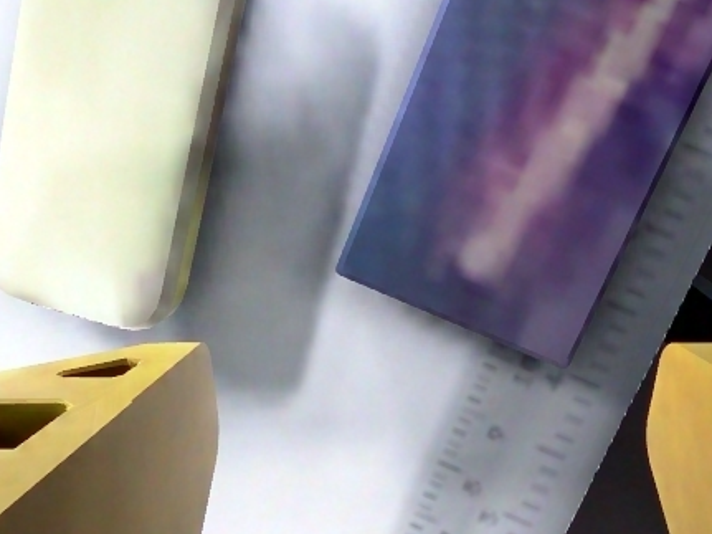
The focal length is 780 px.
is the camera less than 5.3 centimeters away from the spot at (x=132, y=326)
No

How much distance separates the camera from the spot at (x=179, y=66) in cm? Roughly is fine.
~10 centimeters

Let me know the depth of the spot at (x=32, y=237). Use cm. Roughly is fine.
~11 centimeters

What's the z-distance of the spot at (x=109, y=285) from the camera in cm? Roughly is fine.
~11 centimeters

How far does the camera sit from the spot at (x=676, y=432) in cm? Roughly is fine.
~8 centimeters

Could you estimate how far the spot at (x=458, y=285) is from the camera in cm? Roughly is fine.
~11 centimeters

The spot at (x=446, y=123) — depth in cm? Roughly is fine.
~11 centimeters

